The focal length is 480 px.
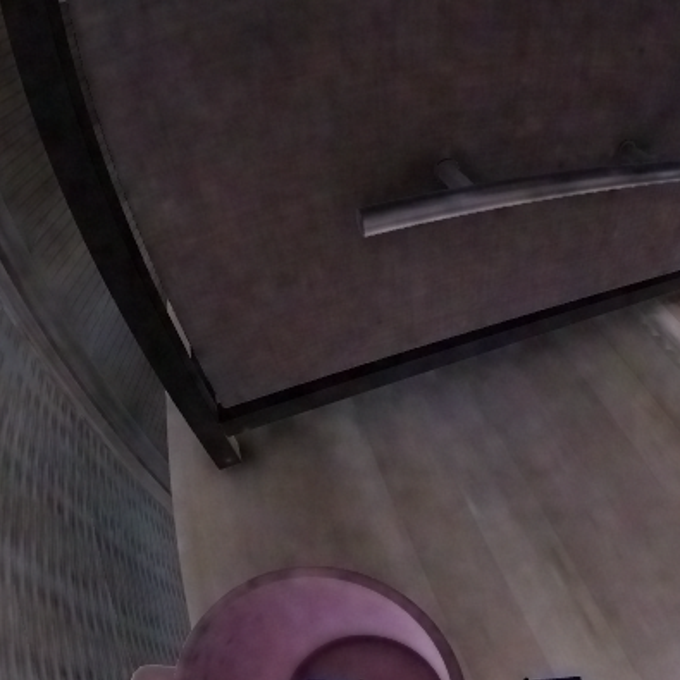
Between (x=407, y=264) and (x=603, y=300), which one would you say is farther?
(x=603, y=300)

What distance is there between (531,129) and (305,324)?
5.07 inches

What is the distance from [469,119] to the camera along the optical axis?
6.62 inches

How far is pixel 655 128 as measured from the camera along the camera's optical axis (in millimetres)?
185

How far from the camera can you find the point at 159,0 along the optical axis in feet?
0.38

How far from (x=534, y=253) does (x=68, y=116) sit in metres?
0.21

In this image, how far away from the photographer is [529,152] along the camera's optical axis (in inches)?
7.23

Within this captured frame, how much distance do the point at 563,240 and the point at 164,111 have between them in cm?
19.2

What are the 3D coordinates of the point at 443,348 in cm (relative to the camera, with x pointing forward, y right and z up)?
(25.4, 5.5, -0.4)

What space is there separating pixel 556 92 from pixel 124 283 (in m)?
0.18

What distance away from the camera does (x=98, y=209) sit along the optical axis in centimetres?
15.1

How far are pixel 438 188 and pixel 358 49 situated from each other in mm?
68

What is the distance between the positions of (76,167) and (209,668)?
0.16m

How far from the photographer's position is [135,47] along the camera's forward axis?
0.12m

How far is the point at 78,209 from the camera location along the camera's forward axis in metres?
0.15

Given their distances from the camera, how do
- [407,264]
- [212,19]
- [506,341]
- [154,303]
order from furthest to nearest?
1. [506,341]
2. [407,264]
3. [154,303]
4. [212,19]

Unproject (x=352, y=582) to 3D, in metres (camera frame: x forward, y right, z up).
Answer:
(0.118, 0.001, -0.064)

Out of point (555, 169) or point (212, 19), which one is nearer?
point (212, 19)

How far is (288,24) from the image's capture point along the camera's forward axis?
0.13m

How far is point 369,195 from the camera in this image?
0.598 feet

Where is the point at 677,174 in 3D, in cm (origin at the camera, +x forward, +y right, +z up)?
(17.0, 14.6, 7.8)

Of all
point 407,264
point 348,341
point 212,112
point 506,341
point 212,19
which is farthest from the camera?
point 506,341

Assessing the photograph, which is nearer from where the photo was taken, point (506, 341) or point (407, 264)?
point (407, 264)
